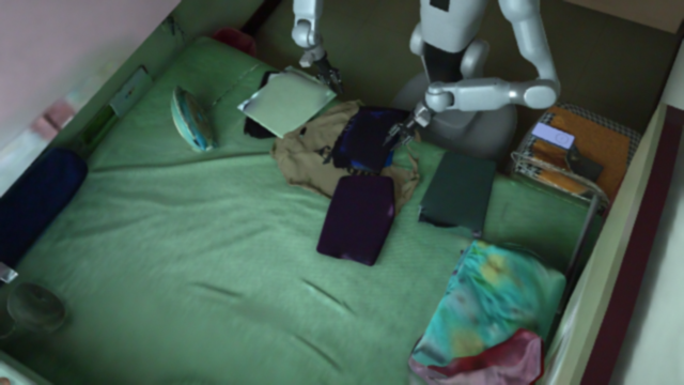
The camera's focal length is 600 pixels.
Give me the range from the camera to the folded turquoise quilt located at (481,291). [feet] 6.4 ft
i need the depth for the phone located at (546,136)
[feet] 7.9 ft
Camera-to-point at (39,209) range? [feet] 7.7 ft
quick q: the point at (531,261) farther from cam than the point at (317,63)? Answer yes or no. no
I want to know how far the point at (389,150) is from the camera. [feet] 7.8 ft
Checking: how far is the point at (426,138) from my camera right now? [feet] 8.7 ft
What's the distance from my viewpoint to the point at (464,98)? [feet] 6.8 ft
